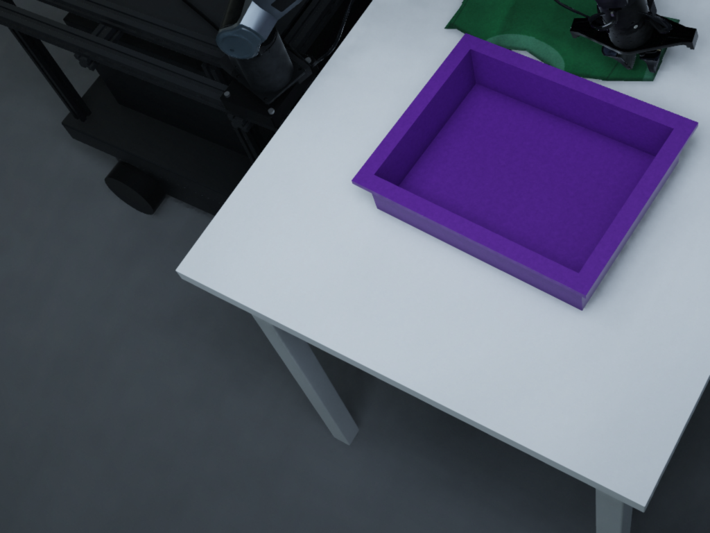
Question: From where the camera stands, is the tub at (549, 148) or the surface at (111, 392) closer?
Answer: tub at (549, 148)

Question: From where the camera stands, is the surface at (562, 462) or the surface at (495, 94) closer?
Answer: surface at (562, 462)

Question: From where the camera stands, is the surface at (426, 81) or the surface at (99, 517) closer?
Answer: surface at (426, 81)

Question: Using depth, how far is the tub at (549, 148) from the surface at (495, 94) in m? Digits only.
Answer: 0.13

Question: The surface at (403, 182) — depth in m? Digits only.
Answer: 1.39

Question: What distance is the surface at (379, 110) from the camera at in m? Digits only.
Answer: 1.46

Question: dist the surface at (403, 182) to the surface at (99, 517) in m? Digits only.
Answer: 1.10

